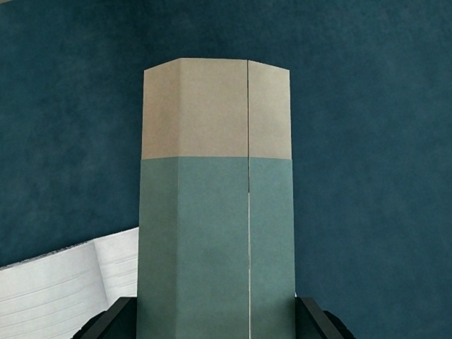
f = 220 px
Measured against the surface at (433,293) and the surface at (427,14), the gripper tips sit closer to the surface at (433,293).
Laterally, the surface at (15,75) lies away from the gripper tips by 0.184 m left.
